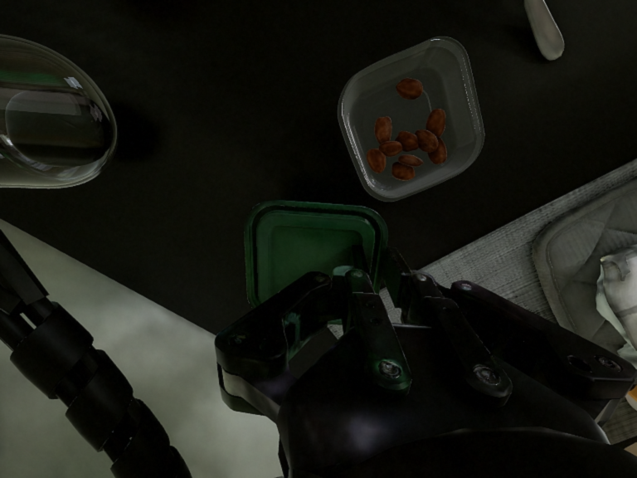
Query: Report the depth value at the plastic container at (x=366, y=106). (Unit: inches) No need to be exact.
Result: 8 in
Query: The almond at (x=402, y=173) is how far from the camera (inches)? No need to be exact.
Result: 8 in
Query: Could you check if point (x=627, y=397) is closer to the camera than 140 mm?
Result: no
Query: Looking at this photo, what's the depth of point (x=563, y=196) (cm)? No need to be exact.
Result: 21 cm
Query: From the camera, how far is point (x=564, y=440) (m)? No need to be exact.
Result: 0.04 m
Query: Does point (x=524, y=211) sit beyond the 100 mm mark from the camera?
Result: yes
